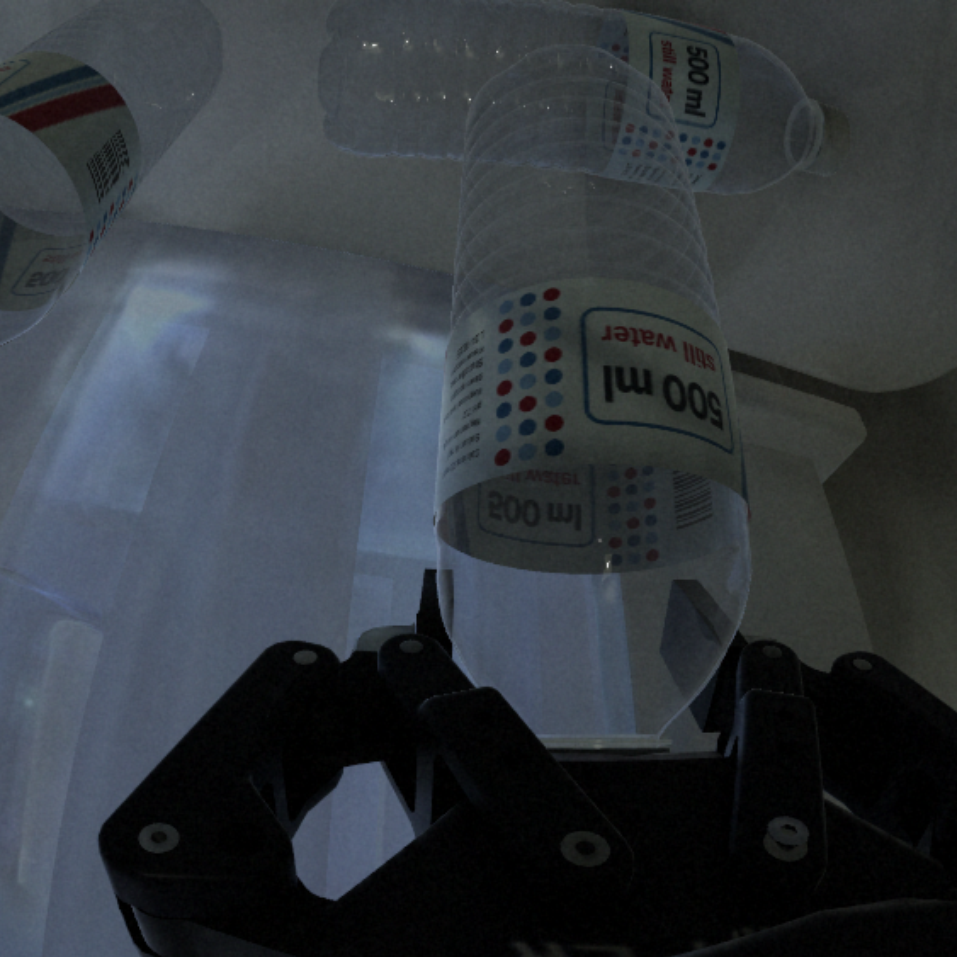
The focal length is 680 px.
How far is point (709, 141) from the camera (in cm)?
19.3
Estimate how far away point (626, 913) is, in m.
0.063
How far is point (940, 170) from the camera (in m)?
0.245
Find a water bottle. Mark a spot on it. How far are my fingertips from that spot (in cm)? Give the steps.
Where the fingertips would meet: at (558, 604), depth ≈ 16.9 cm
Water bottle: at (597, 328), depth ≈ 11.7 cm
Forward = object depth - fingertip depth = 11.7 - 16.9 = -5.2 cm
Right of the fingertips ≈ 0.0 cm
Down from the fingertips ≈ -5.8 cm
Total distance = √(forward² + right² + down²) = √((-5.2)² + 0.0² + (-5.8)²) = 7.8 cm
